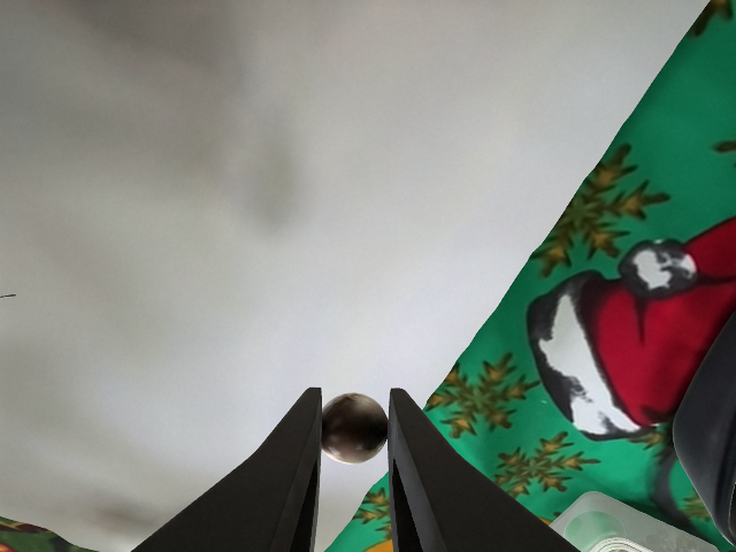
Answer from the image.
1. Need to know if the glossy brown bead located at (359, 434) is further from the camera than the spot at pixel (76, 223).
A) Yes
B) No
B
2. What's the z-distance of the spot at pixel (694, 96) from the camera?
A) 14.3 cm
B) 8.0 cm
A
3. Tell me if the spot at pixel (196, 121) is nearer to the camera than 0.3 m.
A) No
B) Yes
B
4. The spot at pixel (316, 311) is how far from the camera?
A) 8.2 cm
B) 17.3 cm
B
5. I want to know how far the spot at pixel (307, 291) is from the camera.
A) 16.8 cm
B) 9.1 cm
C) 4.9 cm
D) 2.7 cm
A
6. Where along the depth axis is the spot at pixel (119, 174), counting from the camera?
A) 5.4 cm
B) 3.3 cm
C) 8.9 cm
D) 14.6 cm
D
